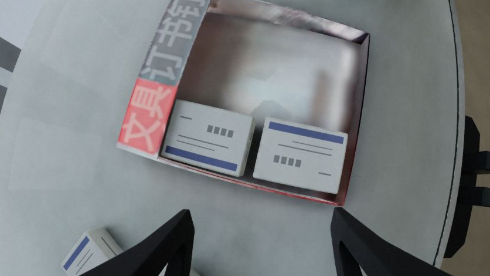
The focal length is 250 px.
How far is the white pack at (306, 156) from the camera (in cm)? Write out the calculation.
True size ≈ 5.4 cm
Edge pixels: (259, 146), (343, 164)
Size in pixels = sqrt((343 - 259)^2 + (164 - 146)^2) = 86 px
Distance = focal length * true size / size in pixels = 250 * 5.4 / 86 = 15.7 cm
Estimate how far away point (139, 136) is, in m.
0.152
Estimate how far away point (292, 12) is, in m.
0.177
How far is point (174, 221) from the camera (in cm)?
8.6
